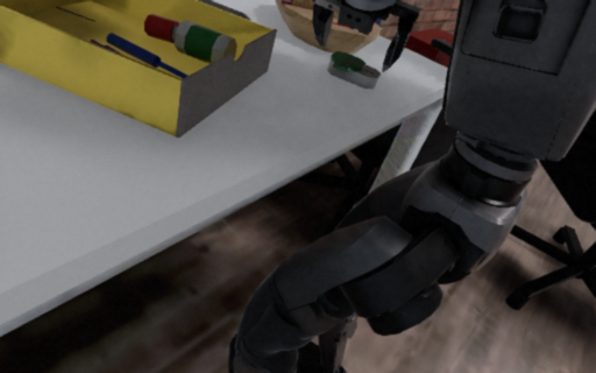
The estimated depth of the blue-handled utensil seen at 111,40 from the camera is 401 mm.
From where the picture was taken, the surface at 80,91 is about 323 mm away.
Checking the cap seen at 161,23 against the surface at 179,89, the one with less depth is the surface at 179,89.
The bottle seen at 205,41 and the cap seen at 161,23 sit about 56 mm from each other.
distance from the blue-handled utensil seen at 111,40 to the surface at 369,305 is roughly 373 mm
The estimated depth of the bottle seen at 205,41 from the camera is 418 mm.
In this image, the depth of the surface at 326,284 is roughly 428 mm.
